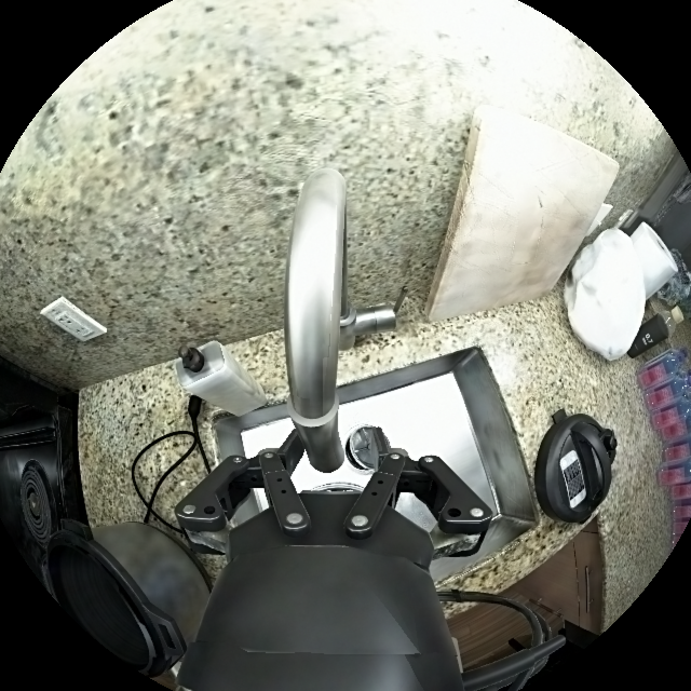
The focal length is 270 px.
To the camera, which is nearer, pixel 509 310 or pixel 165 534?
pixel 165 534

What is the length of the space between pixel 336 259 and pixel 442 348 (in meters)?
0.410

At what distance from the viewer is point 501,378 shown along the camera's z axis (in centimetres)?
44.3

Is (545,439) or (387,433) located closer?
(545,439)

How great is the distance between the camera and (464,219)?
28.9 cm

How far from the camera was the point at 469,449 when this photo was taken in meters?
0.532

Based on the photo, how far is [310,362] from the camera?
101 millimetres

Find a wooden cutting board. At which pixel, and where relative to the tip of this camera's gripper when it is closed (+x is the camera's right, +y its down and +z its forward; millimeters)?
(547,202), offset (311, -283, 89)

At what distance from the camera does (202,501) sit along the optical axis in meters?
0.093

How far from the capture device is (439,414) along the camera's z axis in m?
0.569

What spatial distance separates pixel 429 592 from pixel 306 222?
13.4 cm

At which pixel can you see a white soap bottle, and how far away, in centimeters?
[229, 394], 31.9 centimeters

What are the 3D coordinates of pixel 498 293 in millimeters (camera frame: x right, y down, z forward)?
(299, -102, 456)

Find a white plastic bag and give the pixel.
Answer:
(594, 301)

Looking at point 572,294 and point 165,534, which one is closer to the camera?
point 165,534

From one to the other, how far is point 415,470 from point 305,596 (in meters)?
0.106

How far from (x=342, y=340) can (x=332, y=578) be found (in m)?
0.376

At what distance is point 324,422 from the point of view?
113mm

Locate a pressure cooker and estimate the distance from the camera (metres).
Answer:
(134, 557), 0.181 metres

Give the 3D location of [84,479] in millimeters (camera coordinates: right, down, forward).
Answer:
(-572, 295, 326)

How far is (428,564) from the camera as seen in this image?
0.070 metres
